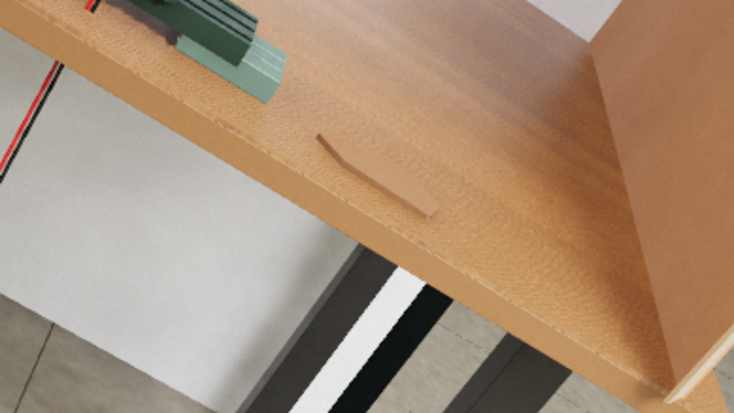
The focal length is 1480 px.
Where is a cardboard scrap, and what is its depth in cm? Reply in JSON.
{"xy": [351, 159], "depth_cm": 105.7}
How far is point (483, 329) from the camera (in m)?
2.933
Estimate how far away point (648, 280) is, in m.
1.263
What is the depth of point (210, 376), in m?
2.109
